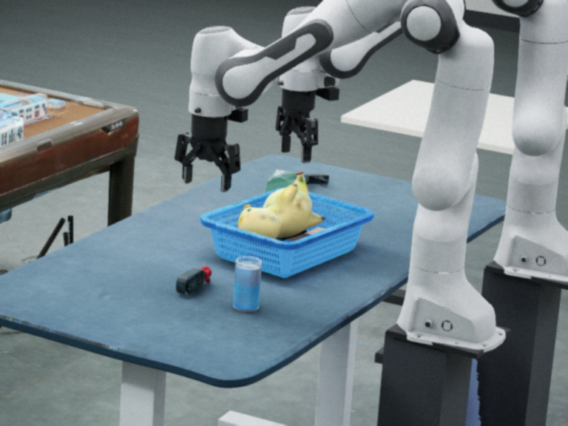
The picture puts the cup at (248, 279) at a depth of 3.8 m.
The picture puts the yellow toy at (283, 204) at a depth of 4.2 m.
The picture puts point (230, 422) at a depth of 5.0 m.
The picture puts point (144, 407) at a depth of 3.8 m.
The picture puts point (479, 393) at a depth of 4.3 m.
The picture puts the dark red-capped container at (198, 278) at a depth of 3.9 m.
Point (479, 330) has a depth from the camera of 3.7 m.
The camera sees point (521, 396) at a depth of 4.3 m.
